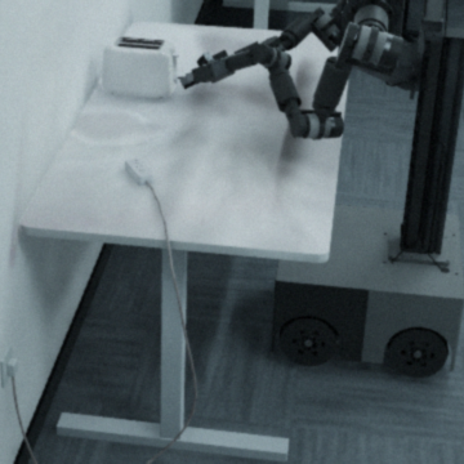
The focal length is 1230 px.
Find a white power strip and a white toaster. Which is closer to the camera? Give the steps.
White power strip: pixel (135, 165), depth: about 347.3 cm
White toaster: pixel (128, 57), depth: about 390.6 cm
Depths: 347.3 < 390.6
Closer to the camera: white power strip
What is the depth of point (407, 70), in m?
3.603
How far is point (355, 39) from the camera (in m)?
3.218
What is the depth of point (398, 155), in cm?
533.8
